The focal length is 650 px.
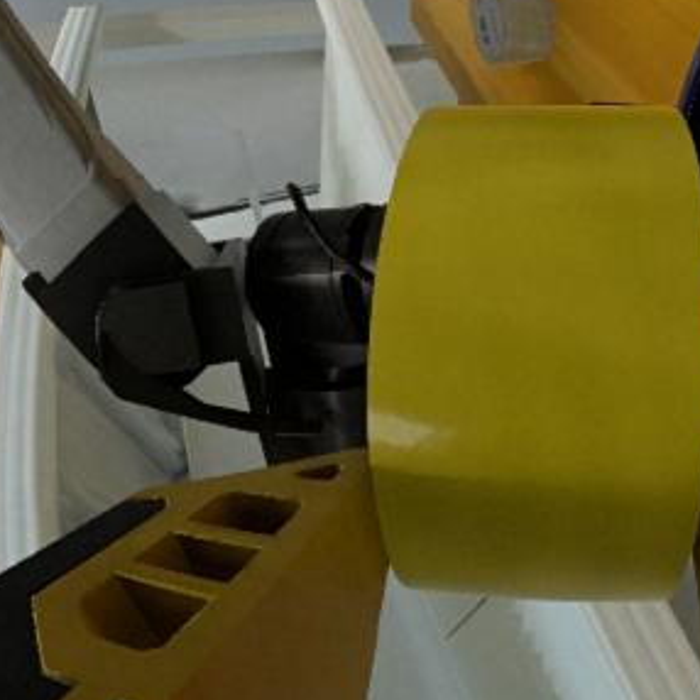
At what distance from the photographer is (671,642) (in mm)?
314

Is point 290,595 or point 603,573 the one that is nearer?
point 290,595

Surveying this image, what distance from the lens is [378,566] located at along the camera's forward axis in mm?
94

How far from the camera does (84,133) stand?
0.761 feet

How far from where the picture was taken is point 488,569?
0.311 feet

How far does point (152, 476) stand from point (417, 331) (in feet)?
2.627

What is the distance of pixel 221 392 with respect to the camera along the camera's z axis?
1.057m

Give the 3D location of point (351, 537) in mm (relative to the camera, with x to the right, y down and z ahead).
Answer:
(-1, 24, 82)

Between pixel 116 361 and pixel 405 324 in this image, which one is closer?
pixel 405 324

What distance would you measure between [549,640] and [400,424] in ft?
1.387

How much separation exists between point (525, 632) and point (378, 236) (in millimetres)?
391

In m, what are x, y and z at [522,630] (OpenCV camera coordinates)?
(0.125, 0.234, 0.486)

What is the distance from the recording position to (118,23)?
2.424 ft

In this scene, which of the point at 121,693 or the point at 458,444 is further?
the point at 458,444

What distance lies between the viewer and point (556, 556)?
0.290 ft

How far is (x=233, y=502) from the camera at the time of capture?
82mm

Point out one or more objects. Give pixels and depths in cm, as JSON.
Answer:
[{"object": "yellow tape roll", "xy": [539, 353], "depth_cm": 7.9}]

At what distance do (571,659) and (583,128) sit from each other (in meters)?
0.413
